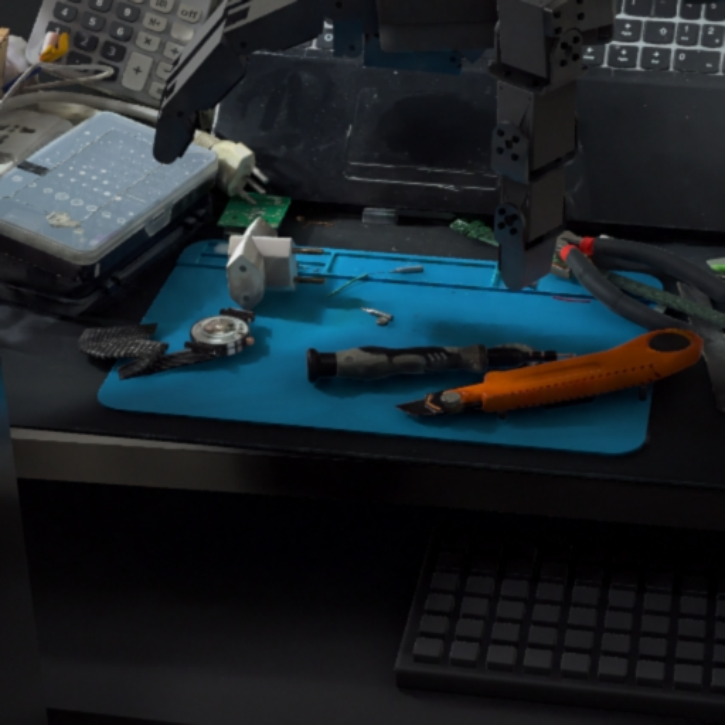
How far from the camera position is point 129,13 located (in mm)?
1346

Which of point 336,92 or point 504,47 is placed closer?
point 504,47

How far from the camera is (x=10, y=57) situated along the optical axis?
134.3cm

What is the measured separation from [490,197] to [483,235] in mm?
29

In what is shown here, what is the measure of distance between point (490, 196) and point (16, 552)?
477 mm

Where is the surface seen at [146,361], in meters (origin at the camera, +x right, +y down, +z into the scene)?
(-0.119, 0.000, 1.105)

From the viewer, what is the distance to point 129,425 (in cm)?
106.3

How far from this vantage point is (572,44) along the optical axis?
0.98 metres

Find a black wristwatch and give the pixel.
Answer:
(105, 341)

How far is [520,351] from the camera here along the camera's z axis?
1.09 meters

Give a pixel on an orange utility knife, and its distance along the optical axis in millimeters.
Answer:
[493, 394], 1051 millimeters

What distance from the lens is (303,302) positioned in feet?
3.84

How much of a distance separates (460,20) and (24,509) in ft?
1.31

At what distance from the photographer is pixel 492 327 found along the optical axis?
1141 millimetres

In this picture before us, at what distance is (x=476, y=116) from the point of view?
1.27m

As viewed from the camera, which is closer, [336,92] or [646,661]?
[646,661]

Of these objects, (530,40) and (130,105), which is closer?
(530,40)

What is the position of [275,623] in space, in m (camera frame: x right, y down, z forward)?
(-0.047, 0.142, 1.086)

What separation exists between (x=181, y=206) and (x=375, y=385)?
0.21 meters

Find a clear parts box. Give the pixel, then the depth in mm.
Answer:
(111, 193), 1190 mm

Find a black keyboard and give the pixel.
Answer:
(626, 616)
